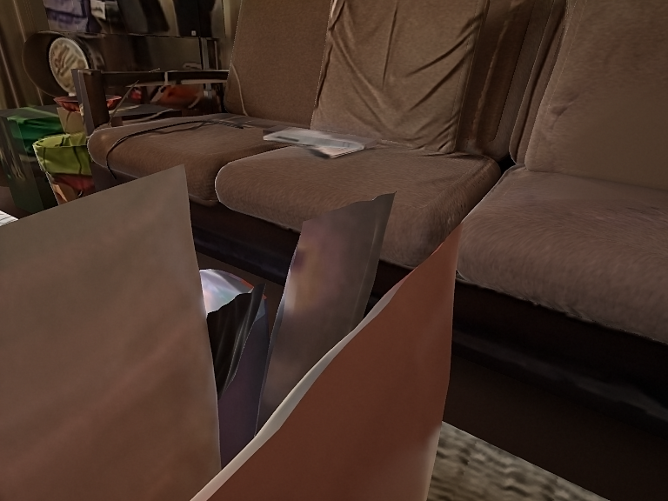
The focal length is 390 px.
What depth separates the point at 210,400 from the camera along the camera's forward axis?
0.203 meters

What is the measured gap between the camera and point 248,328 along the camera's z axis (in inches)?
9.94

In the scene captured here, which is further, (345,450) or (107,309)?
(107,309)

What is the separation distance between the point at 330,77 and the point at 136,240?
4.096 ft

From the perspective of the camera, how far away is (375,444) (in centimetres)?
8.0

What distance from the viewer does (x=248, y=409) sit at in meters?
0.294

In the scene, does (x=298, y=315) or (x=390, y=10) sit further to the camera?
(x=390, y=10)

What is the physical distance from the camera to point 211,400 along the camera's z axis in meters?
0.204

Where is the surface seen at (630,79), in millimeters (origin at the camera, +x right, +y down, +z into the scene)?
(702, -405, 925)

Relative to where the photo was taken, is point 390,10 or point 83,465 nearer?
point 83,465

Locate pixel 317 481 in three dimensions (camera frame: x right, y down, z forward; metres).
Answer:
(-0.003, 0.038, 0.064)

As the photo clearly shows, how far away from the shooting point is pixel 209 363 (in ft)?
0.664

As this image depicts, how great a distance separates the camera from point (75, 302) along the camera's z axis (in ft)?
0.441

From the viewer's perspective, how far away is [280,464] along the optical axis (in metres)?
0.062

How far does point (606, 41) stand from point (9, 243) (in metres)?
1.222

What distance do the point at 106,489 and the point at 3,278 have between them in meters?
0.081

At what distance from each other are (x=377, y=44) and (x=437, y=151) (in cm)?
37.0

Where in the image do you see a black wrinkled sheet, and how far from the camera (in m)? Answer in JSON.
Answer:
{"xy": [237, 314], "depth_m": 0.228}
